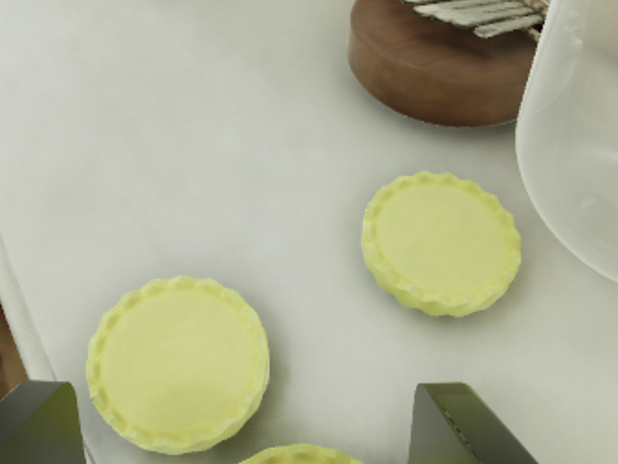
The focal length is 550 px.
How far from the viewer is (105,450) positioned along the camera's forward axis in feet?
0.272

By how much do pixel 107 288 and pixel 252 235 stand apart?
0.031 meters

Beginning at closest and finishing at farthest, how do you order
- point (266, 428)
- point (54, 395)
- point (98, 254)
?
1. point (54, 395)
2. point (266, 428)
3. point (98, 254)

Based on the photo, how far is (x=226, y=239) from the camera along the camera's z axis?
0.358 ft

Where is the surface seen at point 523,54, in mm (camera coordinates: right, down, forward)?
(52, -44, 123)

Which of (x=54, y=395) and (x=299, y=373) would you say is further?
(x=299, y=373)

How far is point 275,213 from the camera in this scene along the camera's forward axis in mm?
113

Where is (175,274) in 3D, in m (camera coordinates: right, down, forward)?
(-0.026, 0.008, 0.104)

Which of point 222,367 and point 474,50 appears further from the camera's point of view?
point 474,50

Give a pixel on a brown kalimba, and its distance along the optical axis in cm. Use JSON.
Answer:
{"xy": [397, 33], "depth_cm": 12.5}

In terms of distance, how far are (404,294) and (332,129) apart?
0.049 meters

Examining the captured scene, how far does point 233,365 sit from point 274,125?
0.207 ft

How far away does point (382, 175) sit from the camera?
120 millimetres

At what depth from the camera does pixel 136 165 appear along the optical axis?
0.399 feet

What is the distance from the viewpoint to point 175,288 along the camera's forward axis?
0.316ft

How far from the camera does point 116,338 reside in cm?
9.0

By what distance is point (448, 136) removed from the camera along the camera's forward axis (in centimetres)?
12.8
